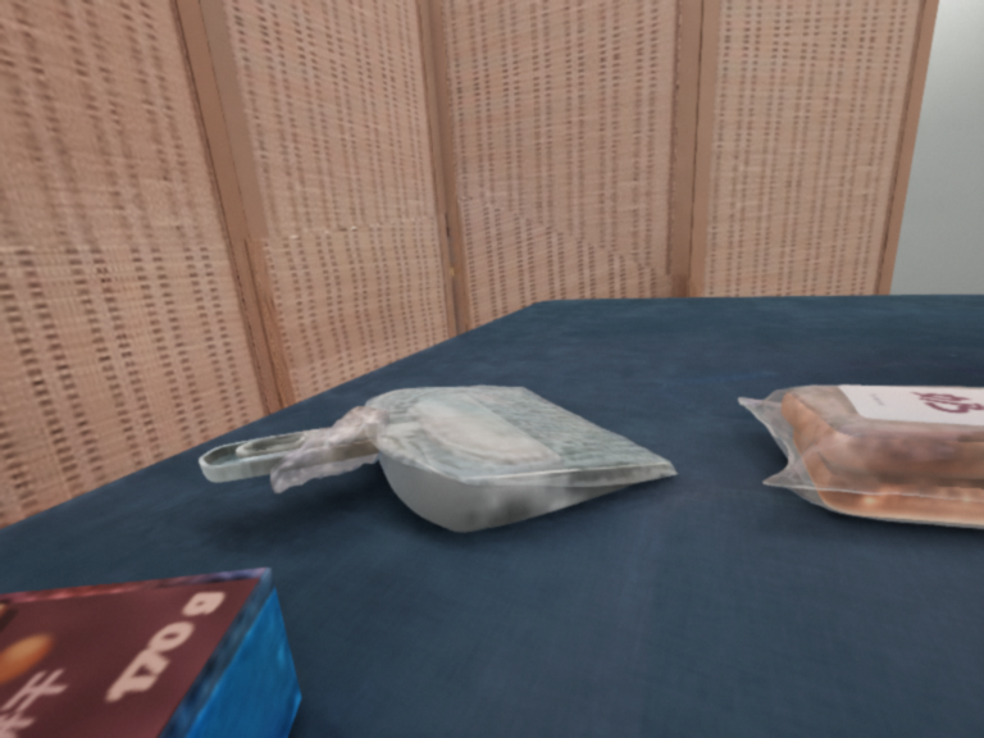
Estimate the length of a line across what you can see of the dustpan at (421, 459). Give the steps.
True size ≈ 20.4 cm
Edge pixels: (199, 465), (655, 453)
Size in pixels = sqrt((655 - 199)^2 + (465 - 453)^2) = 456 px
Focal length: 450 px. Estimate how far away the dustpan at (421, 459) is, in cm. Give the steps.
Depth = focal length * true size / size in pixels = 450 * 20.4 / 456 = 20.1 cm
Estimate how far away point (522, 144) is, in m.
0.950
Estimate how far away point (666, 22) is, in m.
0.804
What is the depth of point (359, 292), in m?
0.853
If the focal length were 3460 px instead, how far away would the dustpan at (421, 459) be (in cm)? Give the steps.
Depth = focal length * true size / size in pixels = 3460 * 20.4 / 456 = 154.8 cm
